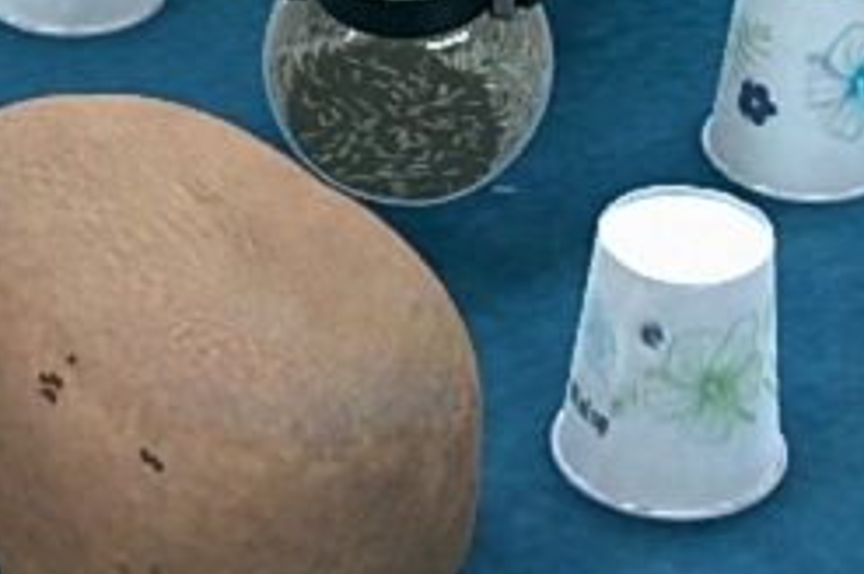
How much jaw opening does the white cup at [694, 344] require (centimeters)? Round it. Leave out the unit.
6
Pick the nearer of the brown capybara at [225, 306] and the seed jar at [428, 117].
brown capybara
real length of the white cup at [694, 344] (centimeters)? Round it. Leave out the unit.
10
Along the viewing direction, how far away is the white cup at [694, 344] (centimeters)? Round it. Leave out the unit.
91
